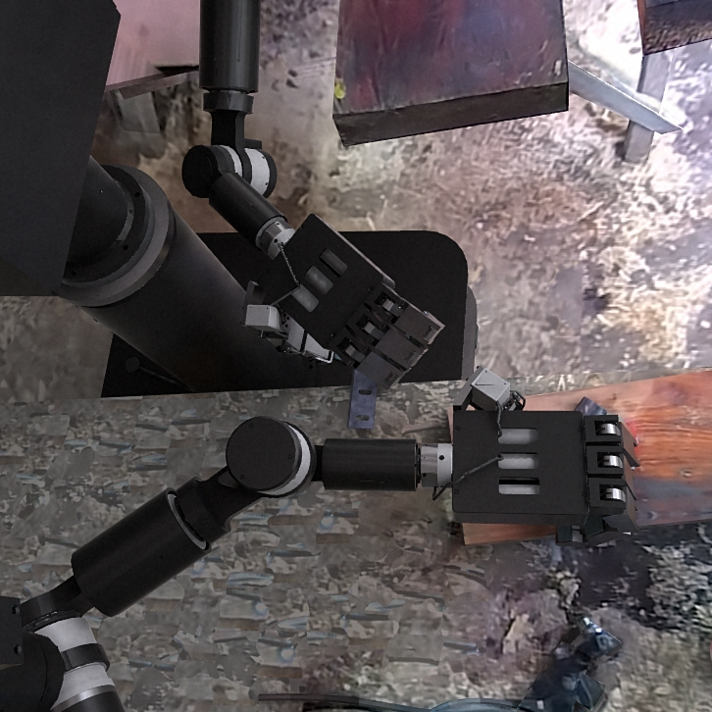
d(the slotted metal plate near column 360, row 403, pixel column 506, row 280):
2.9 ft.
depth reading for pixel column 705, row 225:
5.8 ft.
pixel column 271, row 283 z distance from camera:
3.1 ft.
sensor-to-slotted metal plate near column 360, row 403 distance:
3.3 ft.
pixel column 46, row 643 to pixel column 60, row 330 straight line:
4.7 ft.
